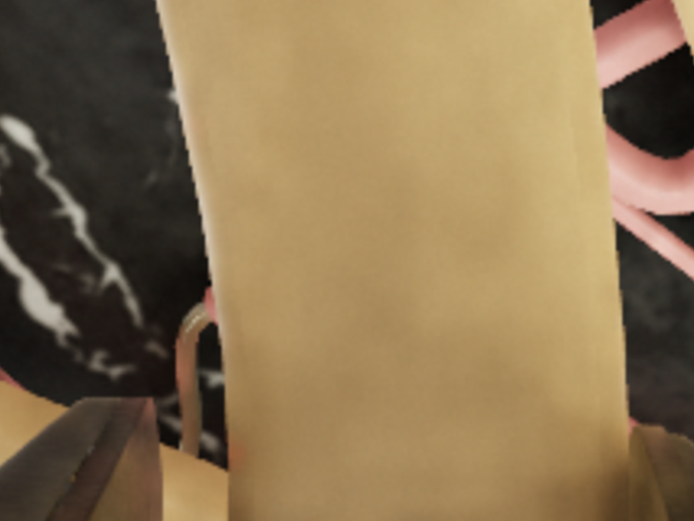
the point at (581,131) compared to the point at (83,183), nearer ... The point at (581,131)
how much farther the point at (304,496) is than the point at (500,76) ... 22 millimeters
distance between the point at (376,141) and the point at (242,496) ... 32 millimeters
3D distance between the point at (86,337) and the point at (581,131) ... 165 millimeters
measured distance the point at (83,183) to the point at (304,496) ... 129 millimeters
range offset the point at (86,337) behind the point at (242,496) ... 137 millimeters
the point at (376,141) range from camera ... 121 millimeters
